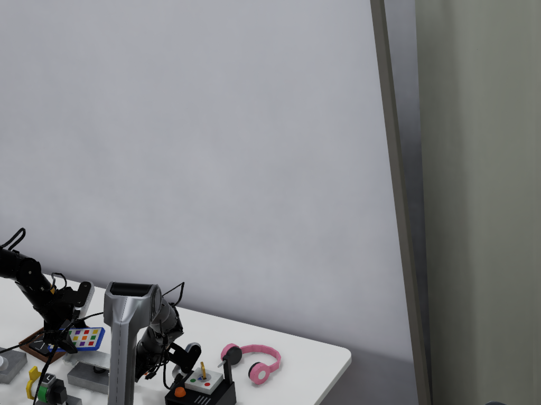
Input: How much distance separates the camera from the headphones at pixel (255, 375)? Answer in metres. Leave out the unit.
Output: 4.39
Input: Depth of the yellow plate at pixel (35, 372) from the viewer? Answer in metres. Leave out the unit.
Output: 4.34
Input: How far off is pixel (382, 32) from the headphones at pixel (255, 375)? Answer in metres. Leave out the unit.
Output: 0.81
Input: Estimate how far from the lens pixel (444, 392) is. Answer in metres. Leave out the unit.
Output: 4.66
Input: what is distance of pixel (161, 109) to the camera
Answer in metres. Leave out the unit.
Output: 4.44
